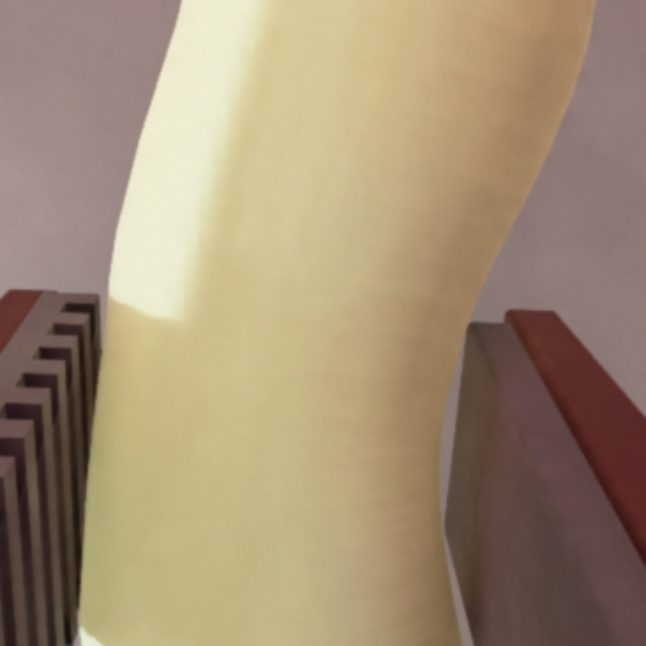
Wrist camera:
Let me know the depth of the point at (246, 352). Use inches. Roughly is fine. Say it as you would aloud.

Two inches

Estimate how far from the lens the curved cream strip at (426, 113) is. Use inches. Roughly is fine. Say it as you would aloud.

Two inches

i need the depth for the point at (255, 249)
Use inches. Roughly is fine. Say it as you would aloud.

Two inches

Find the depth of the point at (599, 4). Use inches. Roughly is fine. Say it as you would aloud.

Seven inches

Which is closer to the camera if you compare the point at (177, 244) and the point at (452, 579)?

The point at (177, 244)

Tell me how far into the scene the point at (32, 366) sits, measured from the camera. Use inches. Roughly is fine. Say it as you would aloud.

Two inches

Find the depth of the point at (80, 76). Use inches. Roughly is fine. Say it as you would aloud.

Six inches

